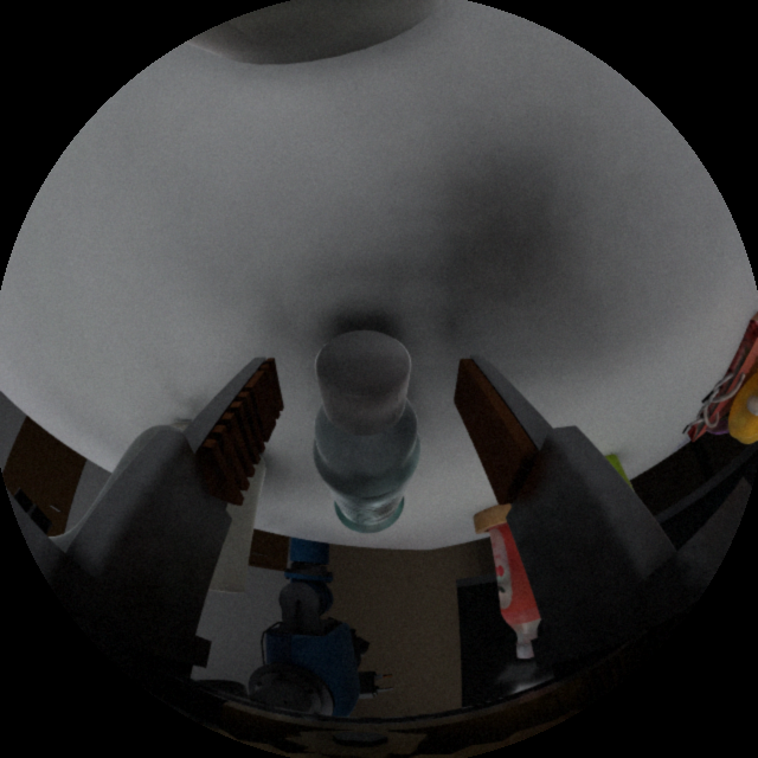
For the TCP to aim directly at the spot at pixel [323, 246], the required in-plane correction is 1.2 cm left and 3.6 cm up.
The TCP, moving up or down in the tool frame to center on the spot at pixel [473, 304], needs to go 1.8 cm up.
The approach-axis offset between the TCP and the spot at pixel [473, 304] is 1.7 cm.
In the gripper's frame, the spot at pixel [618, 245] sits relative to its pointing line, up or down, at 4.9 cm up.
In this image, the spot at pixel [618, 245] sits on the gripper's right.
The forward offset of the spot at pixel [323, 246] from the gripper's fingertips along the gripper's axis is 1.1 cm.
